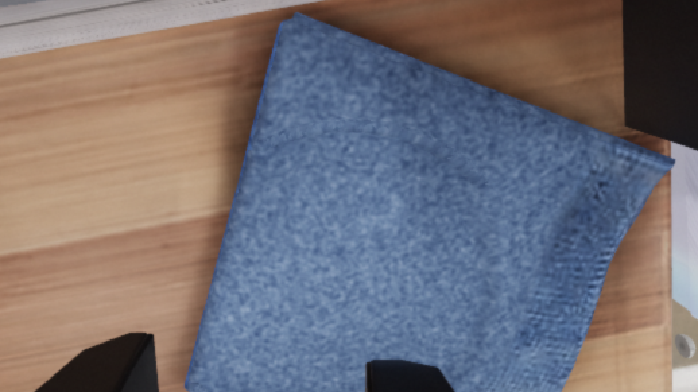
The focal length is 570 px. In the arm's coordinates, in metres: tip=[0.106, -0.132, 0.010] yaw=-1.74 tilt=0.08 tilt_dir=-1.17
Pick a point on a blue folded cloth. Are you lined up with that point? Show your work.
Blue folded cloth: pixel (515, 205)
Spot straight below the gripper: (267, 277)
Error right in the picture ≈ 0.064 m
Error up in the picture ≈ 0.019 m
Picture right, in the arm's axes = (cos(yaw), sin(yaw)) = (cos(-1.74), sin(-1.74)) = (-0.168, -0.986)
Picture up, in the arm's axes = (-sin(yaw), cos(yaw)) = (0.986, -0.168)
Move = error right · picture right + error up · picture up = 0.064 · (-0.168, -0.986) + 0.019 · (0.986, -0.168) = (0.008, -0.066) m
New position = tip + move = (0.106, -0.132) + (0.008, -0.066) = (0.114, -0.198) m
Distance to move = √(0.008² + (-0.066)²) = 0.066 m
Lined up (within 0.02 m)? 0.066 ≥ 0.02, so no
